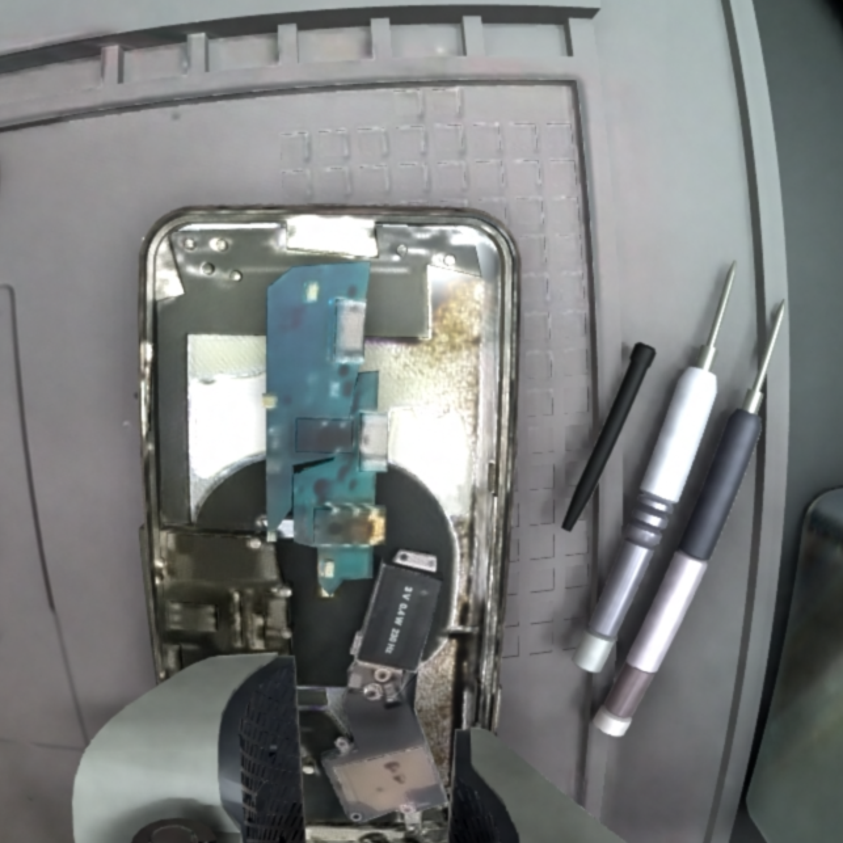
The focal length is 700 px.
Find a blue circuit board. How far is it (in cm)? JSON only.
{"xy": [325, 299], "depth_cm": 12.3}
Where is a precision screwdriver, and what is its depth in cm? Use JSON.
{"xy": [741, 443], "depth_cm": 12.3}
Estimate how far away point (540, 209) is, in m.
0.13
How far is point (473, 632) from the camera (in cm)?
13.2
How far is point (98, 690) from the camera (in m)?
0.13
